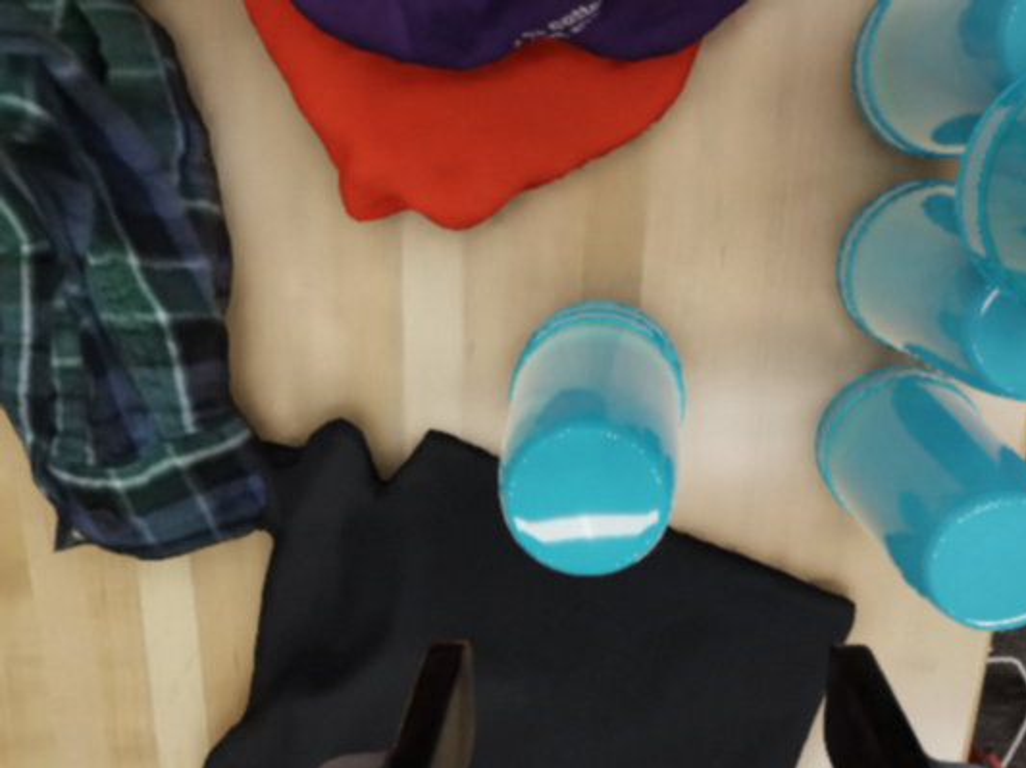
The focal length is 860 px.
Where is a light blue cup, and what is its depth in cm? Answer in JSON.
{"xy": [586, 418], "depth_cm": 25.4}
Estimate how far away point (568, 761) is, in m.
0.40
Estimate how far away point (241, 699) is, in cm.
43.8
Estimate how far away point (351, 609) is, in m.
0.39
